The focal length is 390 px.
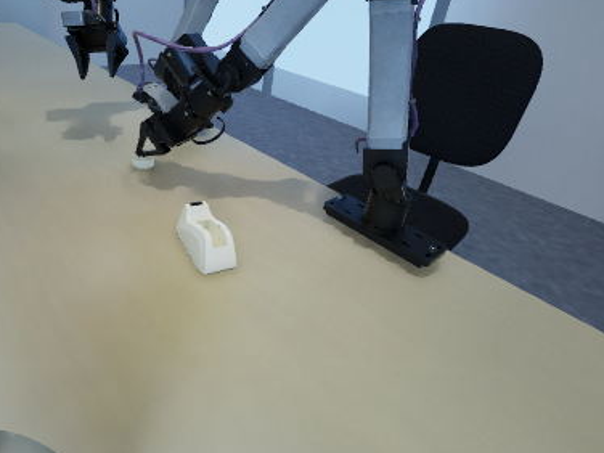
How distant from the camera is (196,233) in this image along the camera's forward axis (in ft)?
1.783

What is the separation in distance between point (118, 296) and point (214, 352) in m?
0.149

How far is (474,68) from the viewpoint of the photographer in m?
1.331

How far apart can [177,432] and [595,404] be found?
0.452 metres

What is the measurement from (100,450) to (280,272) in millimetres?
312

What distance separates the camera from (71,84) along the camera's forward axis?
45.85 inches

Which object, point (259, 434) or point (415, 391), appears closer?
point (259, 434)

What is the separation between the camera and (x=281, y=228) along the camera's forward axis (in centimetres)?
67.5

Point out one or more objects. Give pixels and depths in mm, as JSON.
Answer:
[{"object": "white tape dispenser", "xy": [206, 246], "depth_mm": 527}]

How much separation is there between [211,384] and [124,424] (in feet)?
0.294

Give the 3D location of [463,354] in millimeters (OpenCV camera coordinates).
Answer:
(188, 151, 519)

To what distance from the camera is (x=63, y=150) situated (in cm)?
77.9

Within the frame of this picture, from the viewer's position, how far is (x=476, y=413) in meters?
0.453

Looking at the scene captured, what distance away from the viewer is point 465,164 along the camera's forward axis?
4.659 feet

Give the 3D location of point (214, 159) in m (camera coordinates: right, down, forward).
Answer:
(-0.201, -0.151, 0.860)

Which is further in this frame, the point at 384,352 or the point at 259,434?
the point at 384,352

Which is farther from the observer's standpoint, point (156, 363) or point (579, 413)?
point (579, 413)

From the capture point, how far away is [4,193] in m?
0.612
